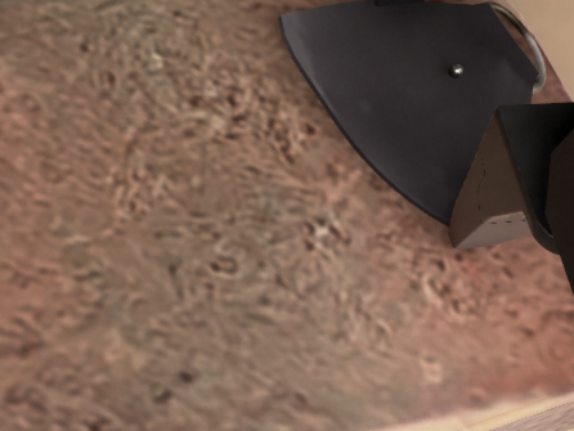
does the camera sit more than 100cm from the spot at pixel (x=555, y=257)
No.
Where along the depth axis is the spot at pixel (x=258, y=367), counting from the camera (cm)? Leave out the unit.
36.7
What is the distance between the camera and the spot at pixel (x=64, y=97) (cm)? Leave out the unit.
38.1
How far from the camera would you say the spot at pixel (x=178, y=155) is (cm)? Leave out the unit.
38.4
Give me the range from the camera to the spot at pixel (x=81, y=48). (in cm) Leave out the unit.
38.8
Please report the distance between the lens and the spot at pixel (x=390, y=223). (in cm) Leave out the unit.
39.6
